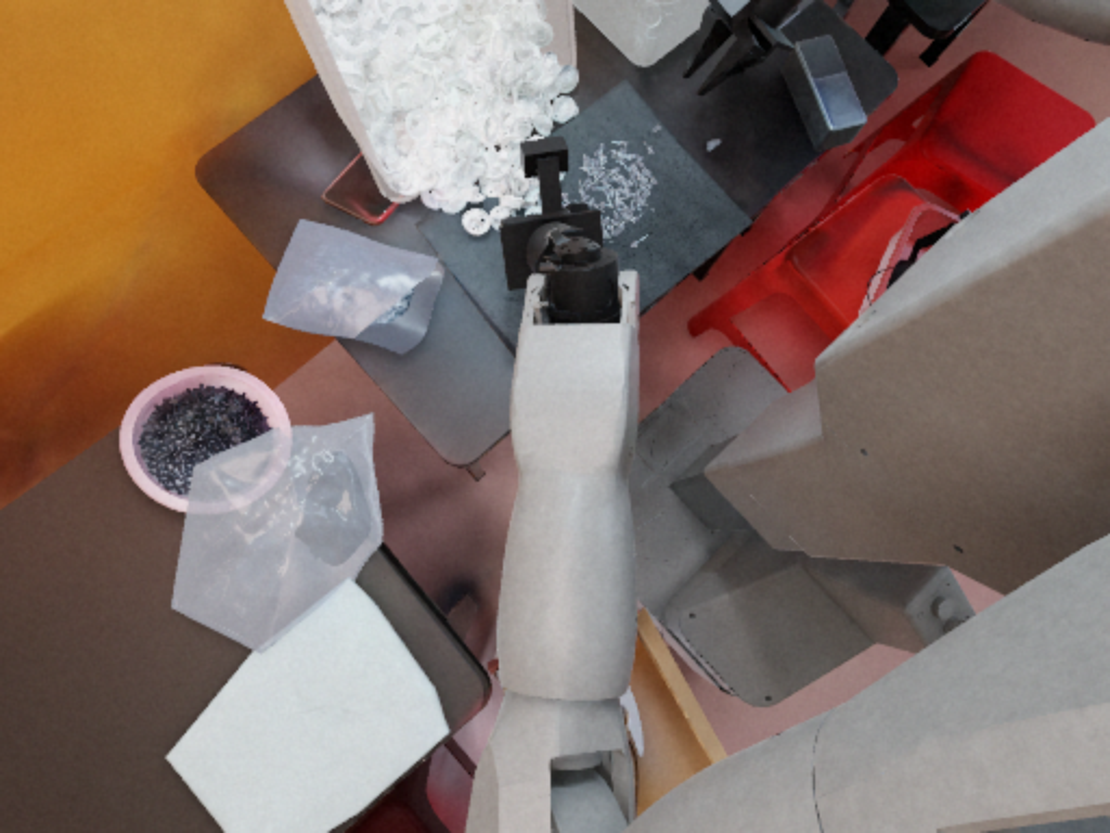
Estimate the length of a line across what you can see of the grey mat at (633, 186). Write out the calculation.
Physical size: about 24.9 cm
Opposite edges: (578, 115), (697, 268)
Apparent size = sqrt((697 - 578)^2 + (268 - 115)^2) = 194 px
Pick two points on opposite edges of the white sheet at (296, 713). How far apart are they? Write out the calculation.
Physical size: about 19.7 cm
Opposite edges: (250, 655), (368, 803)
Apparent size = sqrt((368 - 250)^2 + (803 - 655)^2) = 189 px
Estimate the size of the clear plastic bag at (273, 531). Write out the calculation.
Physical size: about 21.7 cm
Opposite edges: (265, 434), (283, 637)
Apparent size = sqrt((283 - 265)^2 + (637 - 434)^2) = 204 px
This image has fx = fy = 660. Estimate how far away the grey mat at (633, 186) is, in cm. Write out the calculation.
Depth = focal length * physical size / apparent size = 660 * 24.9 / 194 = 84.7 cm
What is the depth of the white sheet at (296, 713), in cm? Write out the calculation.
Depth = focal length * physical size / apparent size = 660 * 19.7 / 189 = 68.8 cm
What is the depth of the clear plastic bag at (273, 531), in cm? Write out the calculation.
Depth = focal length * physical size / apparent size = 660 * 21.7 / 204 = 70.2 cm
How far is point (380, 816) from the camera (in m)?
0.957
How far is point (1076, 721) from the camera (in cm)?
18.2
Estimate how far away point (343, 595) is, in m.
0.719
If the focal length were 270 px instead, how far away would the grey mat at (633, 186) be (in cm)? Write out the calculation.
Depth = focal length * physical size / apparent size = 270 * 24.9 / 194 = 34.7 cm
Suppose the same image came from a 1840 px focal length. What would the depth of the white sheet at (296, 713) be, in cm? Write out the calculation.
Depth = focal length * physical size / apparent size = 1840 * 19.7 / 189 = 191.8 cm
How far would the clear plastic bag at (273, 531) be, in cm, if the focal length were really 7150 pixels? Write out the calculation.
Depth = focal length * physical size / apparent size = 7150 * 21.7 / 204 = 760.6 cm
